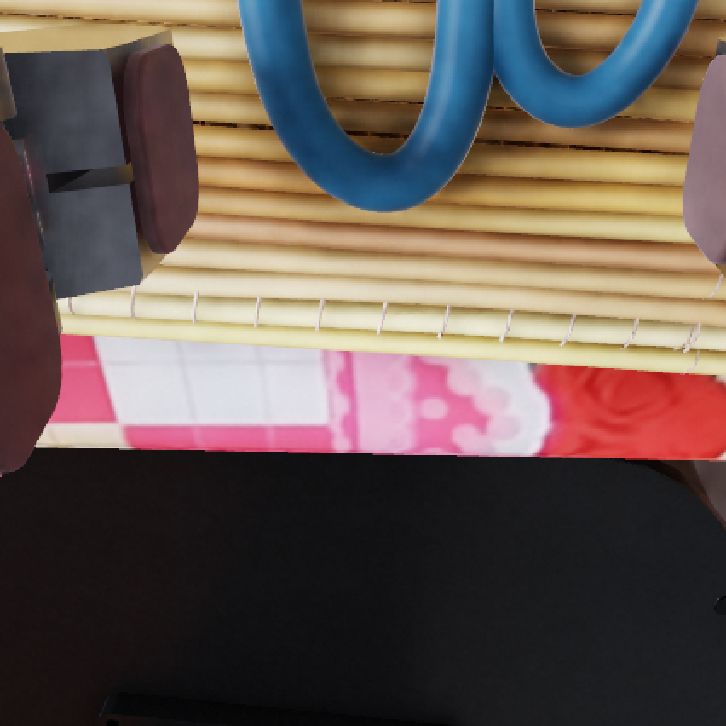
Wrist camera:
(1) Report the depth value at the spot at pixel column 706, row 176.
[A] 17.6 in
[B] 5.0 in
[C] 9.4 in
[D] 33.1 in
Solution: B
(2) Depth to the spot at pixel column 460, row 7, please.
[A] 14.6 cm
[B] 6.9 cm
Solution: A
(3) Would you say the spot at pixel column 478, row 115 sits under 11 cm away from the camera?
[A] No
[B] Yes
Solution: A
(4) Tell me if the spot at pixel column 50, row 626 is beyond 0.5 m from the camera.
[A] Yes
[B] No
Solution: B
